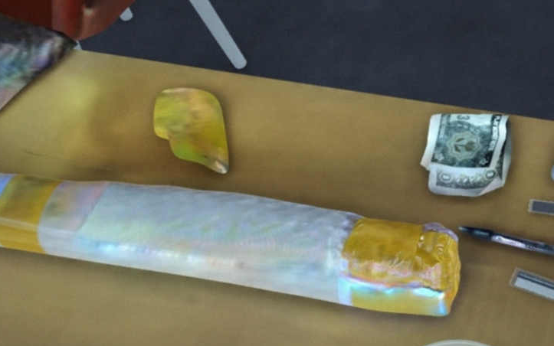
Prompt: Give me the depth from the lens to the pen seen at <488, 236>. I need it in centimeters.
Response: Approx. 66 centimeters.

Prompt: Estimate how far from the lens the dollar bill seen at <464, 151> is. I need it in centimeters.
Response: Approx. 72 centimeters.

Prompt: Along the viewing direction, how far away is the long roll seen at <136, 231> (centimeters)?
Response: Approx. 67 centimeters.

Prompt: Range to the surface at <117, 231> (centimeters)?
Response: Approx. 67 centimeters.

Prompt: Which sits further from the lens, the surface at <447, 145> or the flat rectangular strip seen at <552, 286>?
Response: The surface at <447, 145>.

